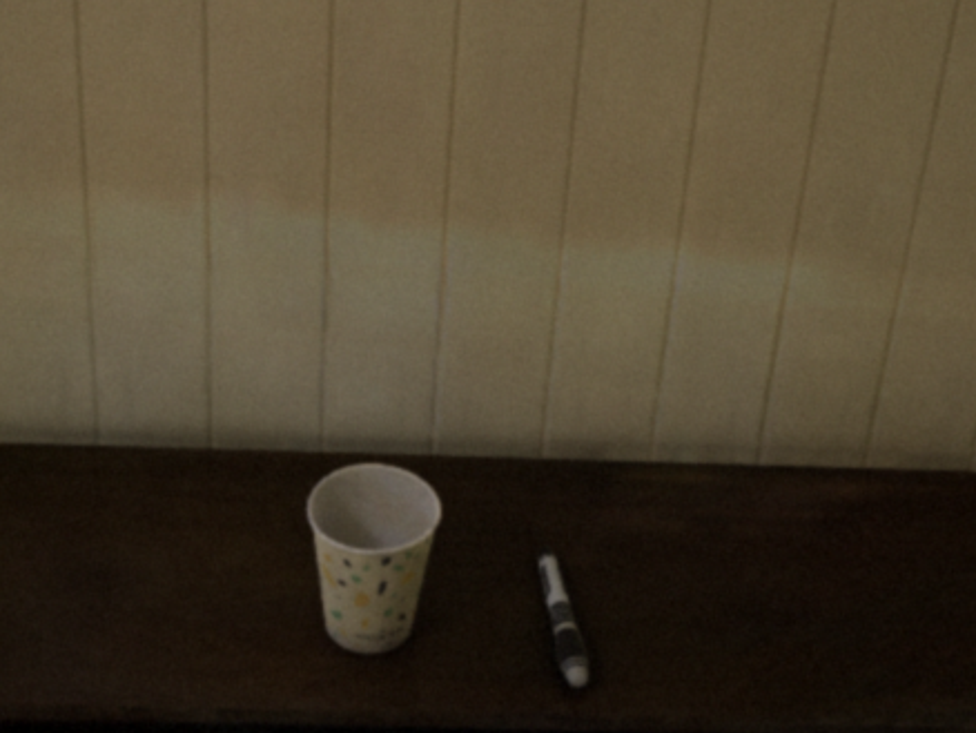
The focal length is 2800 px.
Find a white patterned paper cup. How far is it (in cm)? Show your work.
Pixel: (391, 518)
Edge pixels: (374, 463), (374, 652)
Size in the image = 652 - 463 = 189 px
Actual size ≈ 13.2 cm
Distance = focal length * actual size / size in the image = 2800 * 13.2 / 189 = 195.6 cm
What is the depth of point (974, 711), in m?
1.961
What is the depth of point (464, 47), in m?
1.880
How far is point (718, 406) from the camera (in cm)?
211.8
